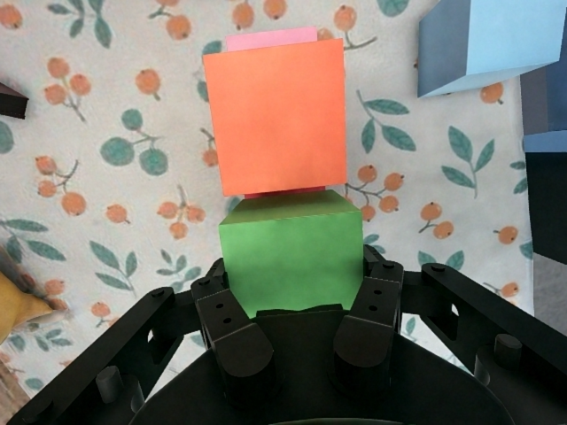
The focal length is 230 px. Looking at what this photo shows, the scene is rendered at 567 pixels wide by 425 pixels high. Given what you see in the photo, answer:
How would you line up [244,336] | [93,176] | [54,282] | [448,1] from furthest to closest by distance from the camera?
[54,282] > [93,176] > [448,1] > [244,336]

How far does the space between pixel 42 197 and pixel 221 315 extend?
0.329 metres

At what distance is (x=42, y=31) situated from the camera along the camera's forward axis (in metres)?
0.232

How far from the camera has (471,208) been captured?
27.7 cm

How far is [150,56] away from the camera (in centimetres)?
23.8

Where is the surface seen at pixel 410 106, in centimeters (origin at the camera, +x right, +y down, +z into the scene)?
(13.6, -11.4, 25.1)

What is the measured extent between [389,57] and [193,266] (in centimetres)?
32.2

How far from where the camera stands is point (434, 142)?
0.850 feet

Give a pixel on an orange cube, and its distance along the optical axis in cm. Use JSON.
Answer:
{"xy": [281, 139], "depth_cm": 12.4}

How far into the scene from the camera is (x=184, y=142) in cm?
25.9

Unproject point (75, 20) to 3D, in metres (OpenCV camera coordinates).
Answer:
(-0.205, -0.189, 0.230)

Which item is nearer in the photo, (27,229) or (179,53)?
(179,53)

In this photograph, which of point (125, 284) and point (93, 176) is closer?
point (93, 176)

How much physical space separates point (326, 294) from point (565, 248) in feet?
1.597

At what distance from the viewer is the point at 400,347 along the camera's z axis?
0.063m

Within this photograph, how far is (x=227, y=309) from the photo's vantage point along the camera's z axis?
7.7cm

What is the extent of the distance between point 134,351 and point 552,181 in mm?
543

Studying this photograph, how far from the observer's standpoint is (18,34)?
9.16 inches
